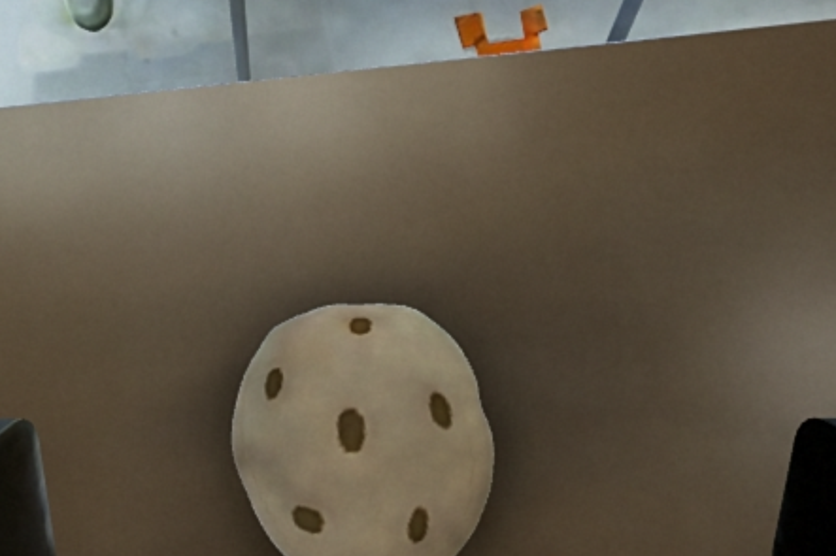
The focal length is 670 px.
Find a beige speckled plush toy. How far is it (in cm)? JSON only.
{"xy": [378, 490], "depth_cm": 10.8}
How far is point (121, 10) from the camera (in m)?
1.183
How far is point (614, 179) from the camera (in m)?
0.162
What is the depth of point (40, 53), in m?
1.158
